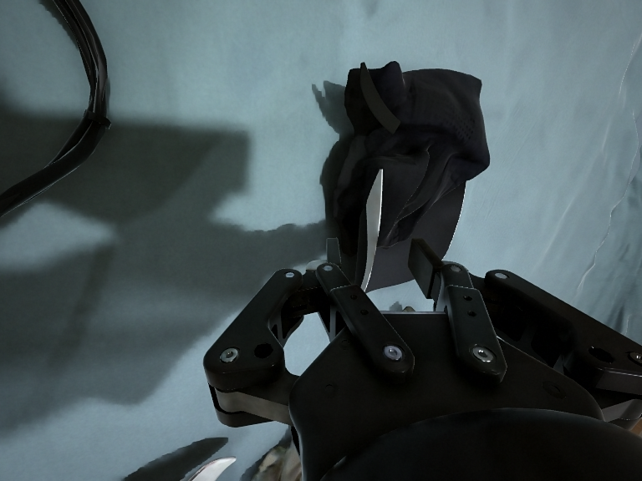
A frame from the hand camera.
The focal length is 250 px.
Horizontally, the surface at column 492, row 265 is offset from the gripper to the right.
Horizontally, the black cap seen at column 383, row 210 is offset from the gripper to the right.
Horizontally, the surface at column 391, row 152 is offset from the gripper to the right.
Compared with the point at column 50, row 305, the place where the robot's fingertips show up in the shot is higher.
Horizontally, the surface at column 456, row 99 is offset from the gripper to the right.
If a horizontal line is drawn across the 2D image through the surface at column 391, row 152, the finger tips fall below it.
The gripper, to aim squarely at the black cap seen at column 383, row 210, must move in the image up.
